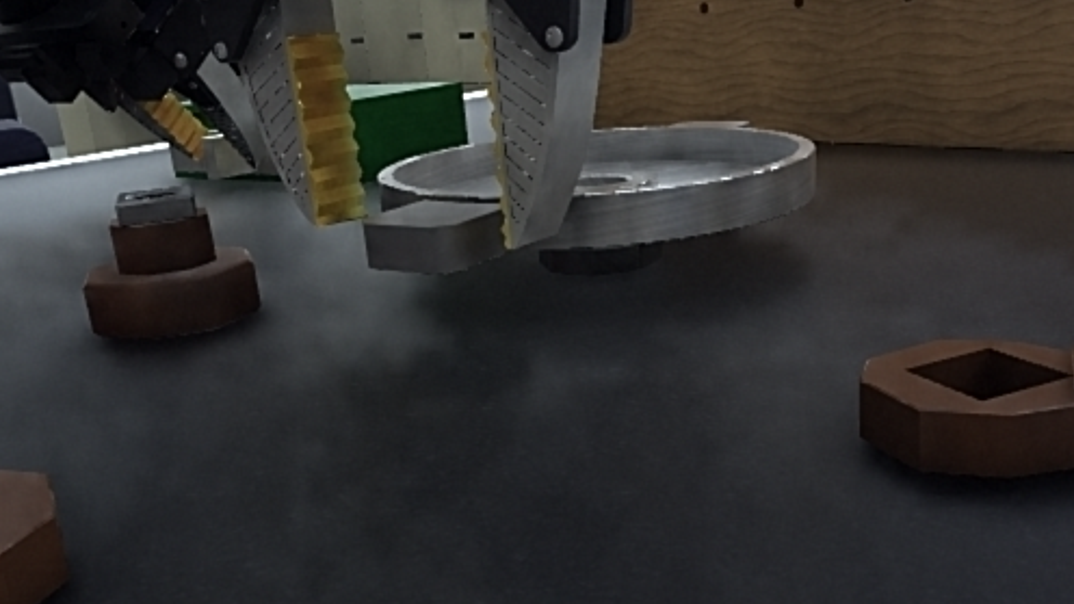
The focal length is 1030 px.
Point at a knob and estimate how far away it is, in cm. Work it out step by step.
Position in the image: (163, 276)
Endpoints: (86, 275), (243, 249)
Apparent size = √((243 − 86)² + (275 − 249)²) = 159 px
True size ≈ 3.8 cm
Depth = focal length × true size / apparent size = 1030 × 3.8 / 159 = 24.6 cm
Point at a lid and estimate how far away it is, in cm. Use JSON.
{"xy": [702, 167], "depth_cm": 31.3}
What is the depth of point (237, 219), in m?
0.395
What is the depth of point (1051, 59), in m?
0.383
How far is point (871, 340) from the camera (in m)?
0.209
